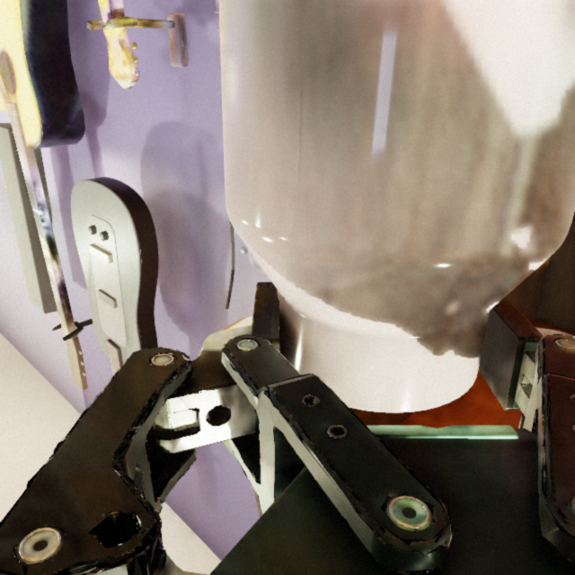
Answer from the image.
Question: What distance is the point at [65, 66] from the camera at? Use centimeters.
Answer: 119.0

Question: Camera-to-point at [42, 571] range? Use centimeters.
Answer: 6.6

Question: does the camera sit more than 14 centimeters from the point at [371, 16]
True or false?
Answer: False.

